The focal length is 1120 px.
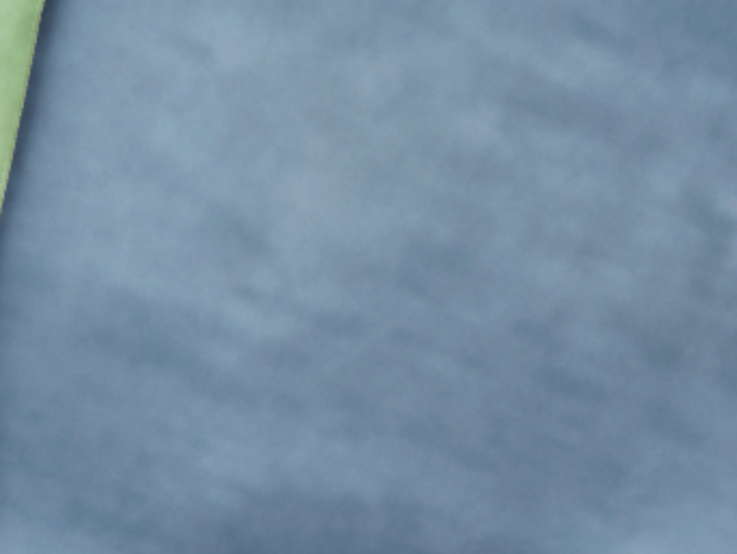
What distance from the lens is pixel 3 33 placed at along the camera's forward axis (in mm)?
137

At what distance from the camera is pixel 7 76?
138 millimetres

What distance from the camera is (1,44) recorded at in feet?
0.451

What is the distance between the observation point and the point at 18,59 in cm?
13.8

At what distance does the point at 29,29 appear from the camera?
138mm
